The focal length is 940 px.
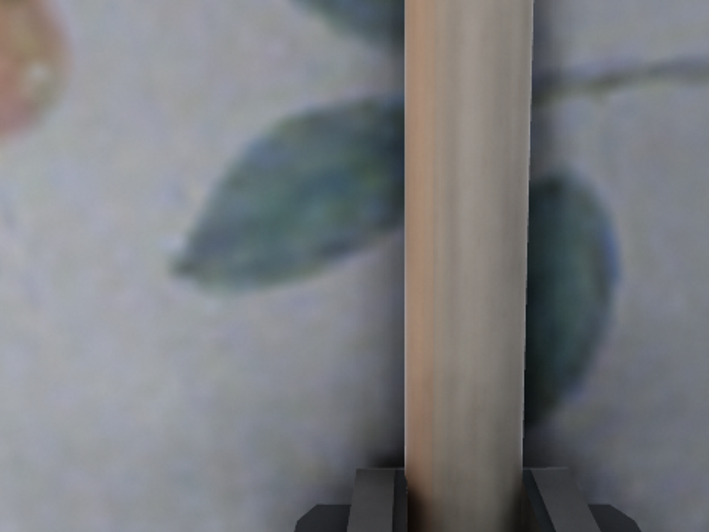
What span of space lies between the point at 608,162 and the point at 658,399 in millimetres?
33

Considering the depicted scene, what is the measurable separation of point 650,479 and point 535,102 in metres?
0.054

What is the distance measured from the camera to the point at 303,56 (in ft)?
0.393

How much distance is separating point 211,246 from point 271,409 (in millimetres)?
24

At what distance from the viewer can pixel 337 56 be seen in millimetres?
119

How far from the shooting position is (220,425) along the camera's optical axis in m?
0.129

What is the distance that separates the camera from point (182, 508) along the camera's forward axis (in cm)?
13.1

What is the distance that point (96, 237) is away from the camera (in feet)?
0.410

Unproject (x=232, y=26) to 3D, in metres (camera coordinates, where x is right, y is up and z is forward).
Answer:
(-0.015, 0.030, 0.119)

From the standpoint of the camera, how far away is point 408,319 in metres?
0.113

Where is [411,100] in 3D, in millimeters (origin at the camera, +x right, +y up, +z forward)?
(7, 19, 108)

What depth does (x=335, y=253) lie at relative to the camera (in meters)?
0.124

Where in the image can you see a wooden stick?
(462, 320)

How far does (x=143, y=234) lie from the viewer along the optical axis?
125 mm
